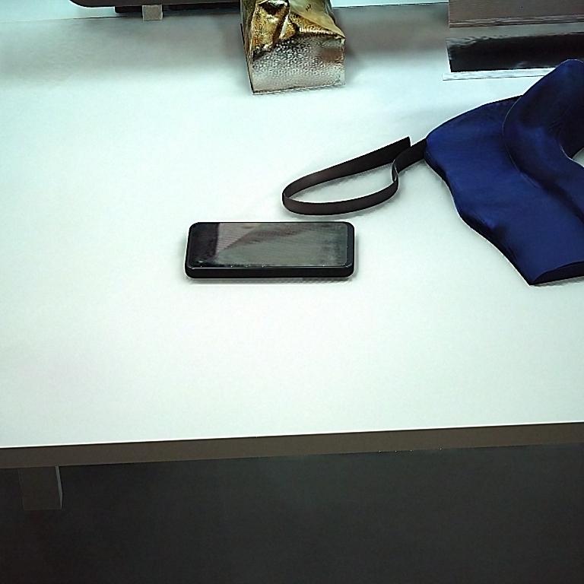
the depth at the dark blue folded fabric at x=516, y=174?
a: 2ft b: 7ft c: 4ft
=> b
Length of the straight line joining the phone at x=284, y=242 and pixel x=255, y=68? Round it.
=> 1ft
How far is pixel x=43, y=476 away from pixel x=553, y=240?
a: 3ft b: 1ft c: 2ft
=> a
